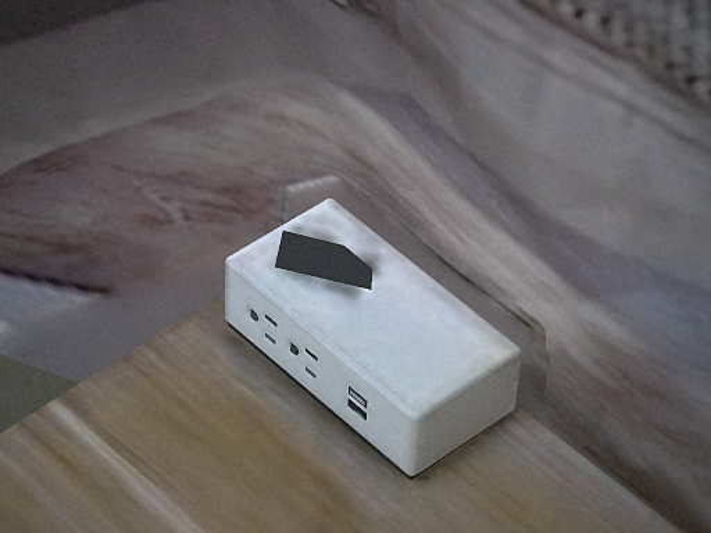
- Tell which is farther away: point (27, 410) or the white box located at (282, 288).
- Point (27, 410)
- Range to point (463, 465)?
- 1.36 m
- What distance separates point (190, 485) from the camera?
- 1.34 m
